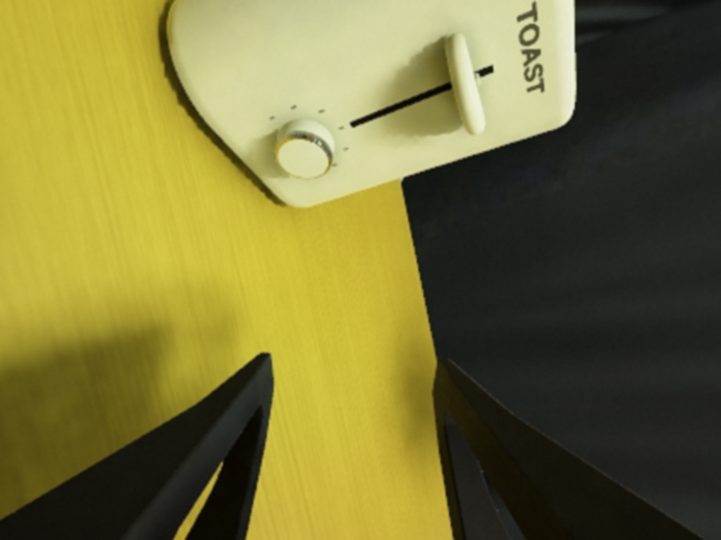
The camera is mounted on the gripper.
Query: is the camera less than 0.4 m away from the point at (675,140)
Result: no
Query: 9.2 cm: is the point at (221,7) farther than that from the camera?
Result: yes
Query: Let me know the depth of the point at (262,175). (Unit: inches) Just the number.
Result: 8.4
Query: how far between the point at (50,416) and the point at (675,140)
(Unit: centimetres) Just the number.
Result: 95.8
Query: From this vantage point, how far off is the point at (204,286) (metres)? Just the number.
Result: 0.177
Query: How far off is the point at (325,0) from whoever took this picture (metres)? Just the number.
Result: 0.145
